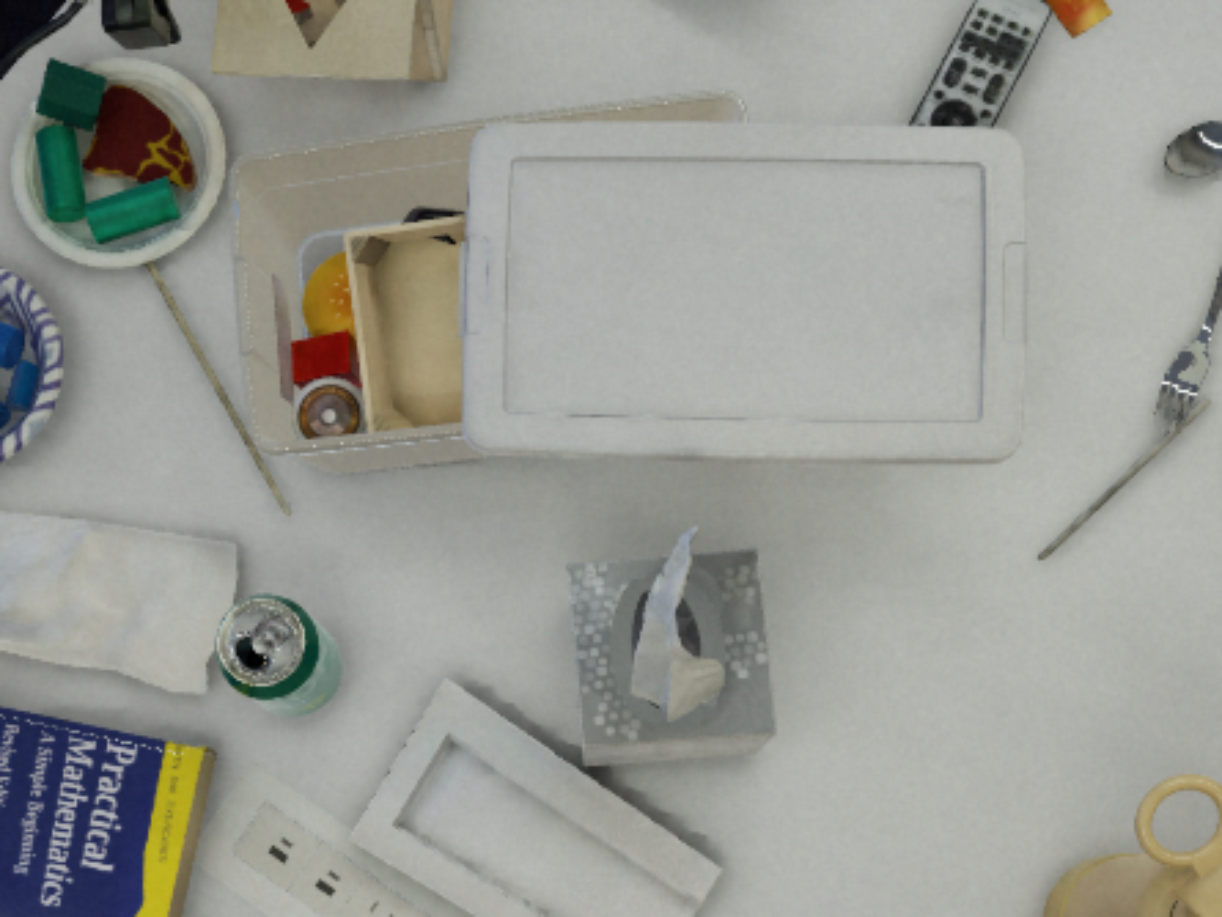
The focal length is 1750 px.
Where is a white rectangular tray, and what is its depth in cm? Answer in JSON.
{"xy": [498, 805], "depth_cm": 113.5}
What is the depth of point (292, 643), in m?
1.054
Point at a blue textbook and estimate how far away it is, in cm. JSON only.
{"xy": [15, 830], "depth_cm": 113.4}
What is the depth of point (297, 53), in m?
1.086
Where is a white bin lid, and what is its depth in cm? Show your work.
Pixel: (838, 319)
Endpoints: (458, 288), (1026, 297)
Size in pixels = sqrt((1026 - 458)**2 + (297 - 288)**2) = 568 px
Actual size ~ 33.7 cm
Depth = focal length * actual size / size in pixels = 1750 * 33.7 / 568 = 103.8 cm
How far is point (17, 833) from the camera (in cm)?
113.3
